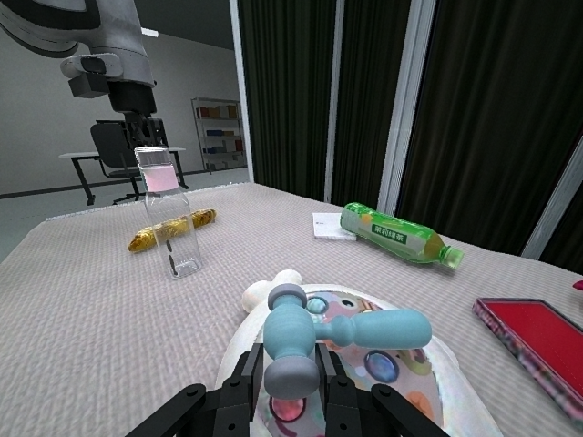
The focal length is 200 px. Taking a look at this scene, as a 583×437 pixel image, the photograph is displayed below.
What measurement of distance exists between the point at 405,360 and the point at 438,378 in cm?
2.2

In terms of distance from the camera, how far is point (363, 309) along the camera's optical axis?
0.693 ft

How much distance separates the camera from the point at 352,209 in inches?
17.04

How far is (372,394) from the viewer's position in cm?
9.3

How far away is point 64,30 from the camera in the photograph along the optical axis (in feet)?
1.01

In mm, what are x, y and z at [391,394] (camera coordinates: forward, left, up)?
(92, -45, -80)

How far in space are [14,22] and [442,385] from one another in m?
0.68

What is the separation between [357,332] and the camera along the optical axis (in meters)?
0.14

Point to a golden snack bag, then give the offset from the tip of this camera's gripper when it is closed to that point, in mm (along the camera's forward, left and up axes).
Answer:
(145,235), offset (292, 308, 61)

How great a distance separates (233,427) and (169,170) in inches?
12.26

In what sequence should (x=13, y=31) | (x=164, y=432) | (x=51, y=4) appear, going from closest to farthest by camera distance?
(x=164, y=432), (x=51, y=4), (x=13, y=31)

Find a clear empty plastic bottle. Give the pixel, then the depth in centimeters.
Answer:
(167, 204), 29.9 centimeters

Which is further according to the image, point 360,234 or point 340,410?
point 360,234

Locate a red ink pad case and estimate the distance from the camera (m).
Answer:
[544,324], 0.223 m

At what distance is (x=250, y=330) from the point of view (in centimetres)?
19.2

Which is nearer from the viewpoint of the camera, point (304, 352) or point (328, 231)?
point (304, 352)

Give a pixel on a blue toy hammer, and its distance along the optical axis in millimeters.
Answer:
[281,325], 135 millimeters

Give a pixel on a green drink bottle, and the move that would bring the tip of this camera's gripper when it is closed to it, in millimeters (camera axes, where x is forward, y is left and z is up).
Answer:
[354,218], offset (290, -135, 98)

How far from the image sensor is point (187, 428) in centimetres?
8.6

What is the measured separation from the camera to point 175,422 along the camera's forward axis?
0.08m

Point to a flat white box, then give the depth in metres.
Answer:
(328,229), 0.478 metres

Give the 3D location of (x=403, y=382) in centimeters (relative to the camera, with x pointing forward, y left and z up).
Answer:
(14.8, -8.2, -12.0)

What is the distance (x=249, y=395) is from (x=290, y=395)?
32 millimetres
